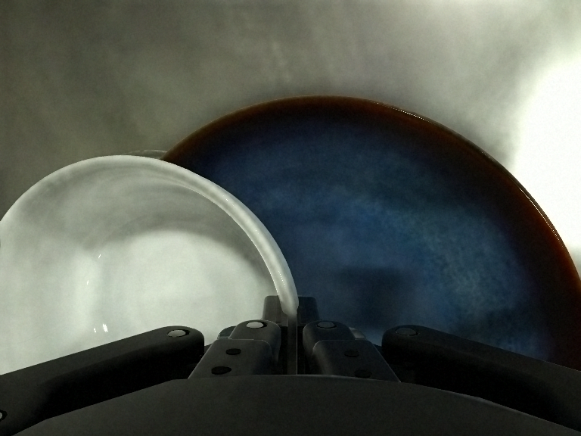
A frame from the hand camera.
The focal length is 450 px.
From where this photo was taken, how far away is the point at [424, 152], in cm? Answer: 18 cm
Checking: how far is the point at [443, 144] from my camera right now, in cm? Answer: 18 cm
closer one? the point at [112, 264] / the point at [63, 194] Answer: the point at [63, 194]
